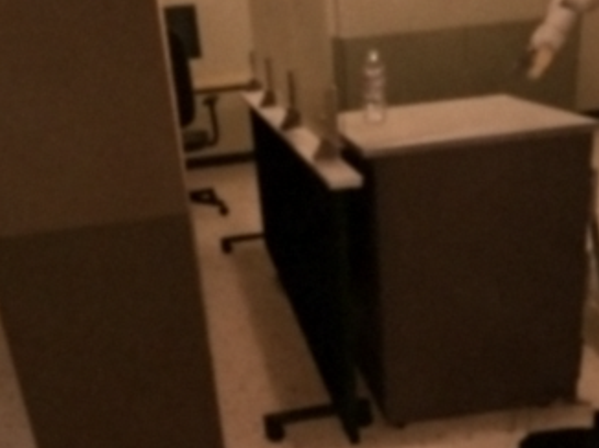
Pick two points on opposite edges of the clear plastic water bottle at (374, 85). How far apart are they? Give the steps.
Real size ≈ 18.2 cm
Opposite edges: (374, 56), (374, 124)
Size in pixels = 124 - 56 = 68 px
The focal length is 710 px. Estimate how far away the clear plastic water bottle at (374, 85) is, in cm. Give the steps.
Depth = focal length × real size / size in pixels = 710 × 18.2 / 68 = 190.0 cm
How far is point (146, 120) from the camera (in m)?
1.48
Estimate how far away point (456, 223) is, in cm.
183.1
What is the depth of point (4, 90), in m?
1.41
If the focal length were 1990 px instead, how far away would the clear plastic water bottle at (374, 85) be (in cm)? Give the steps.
Depth = focal length × real size / size in pixels = 1990 × 18.2 / 68 = 532.6 cm
